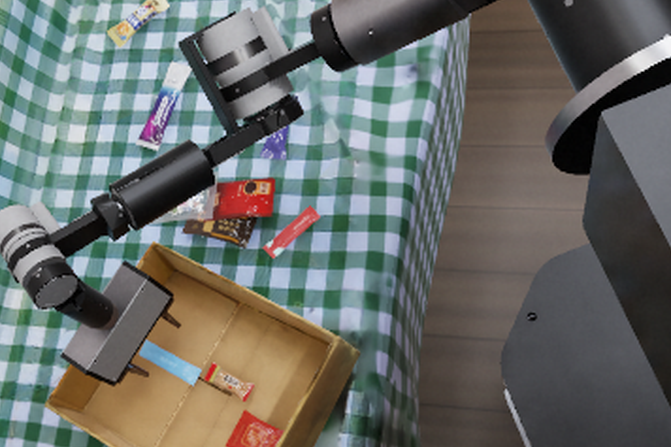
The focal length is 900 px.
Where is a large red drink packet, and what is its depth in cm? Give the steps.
Position in the image: (247, 191)
Edges: (215, 201), (273, 196)
Span in the image = √((273 - 215)² + (201 - 196)²) = 58 px
Physical span ≈ 9.1 cm
Distance = focal length · physical span / span in the image = 900 · 9.1 / 58 = 141.2 cm
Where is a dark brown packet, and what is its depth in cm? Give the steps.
Position in the image: (242, 236)
Edges: (192, 218), (252, 233)
Span in the image = √((252 - 192)² + (233 - 218)²) = 62 px
Physical span ≈ 9.8 cm
Distance = focal length · physical span / span in the image = 900 · 9.8 / 62 = 142.3 cm
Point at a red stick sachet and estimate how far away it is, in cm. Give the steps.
Position in the image: (281, 238)
Edges: (268, 252), (315, 211)
Span in the image = √((315 - 268)² + (252 - 211)²) = 62 px
Physical span ≈ 9.4 cm
Distance = focal length · physical span / span in the image = 900 · 9.4 / 62 = 136.5 cm
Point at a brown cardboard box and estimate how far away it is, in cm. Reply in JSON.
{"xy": [278, 366], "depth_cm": 126.5}
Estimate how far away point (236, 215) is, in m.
1.36
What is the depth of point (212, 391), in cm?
128.3
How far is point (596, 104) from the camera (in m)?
0.70
